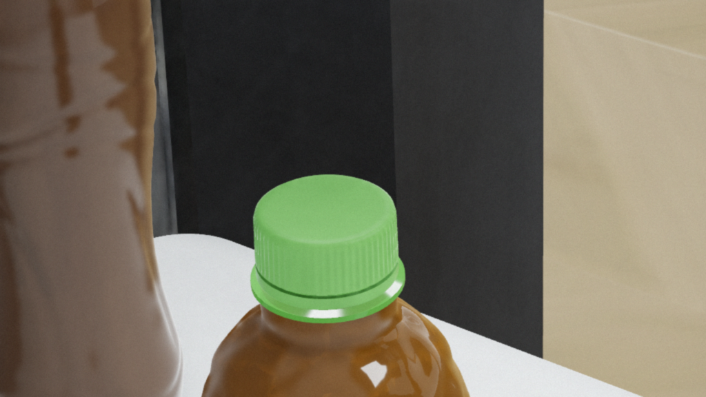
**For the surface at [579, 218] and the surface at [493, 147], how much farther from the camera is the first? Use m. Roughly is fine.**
0.9 m

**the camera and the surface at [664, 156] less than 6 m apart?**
Yep

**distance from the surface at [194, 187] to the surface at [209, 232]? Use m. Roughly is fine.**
0.1 m

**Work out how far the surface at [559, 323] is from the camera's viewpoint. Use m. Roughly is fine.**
2.2 m

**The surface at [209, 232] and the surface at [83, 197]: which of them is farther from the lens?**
The surface at [209, 232]

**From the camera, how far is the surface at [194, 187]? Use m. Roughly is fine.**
1.6 m

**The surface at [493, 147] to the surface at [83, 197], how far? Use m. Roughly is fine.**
0.7 m

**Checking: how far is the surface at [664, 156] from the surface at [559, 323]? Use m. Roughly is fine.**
0.3 m

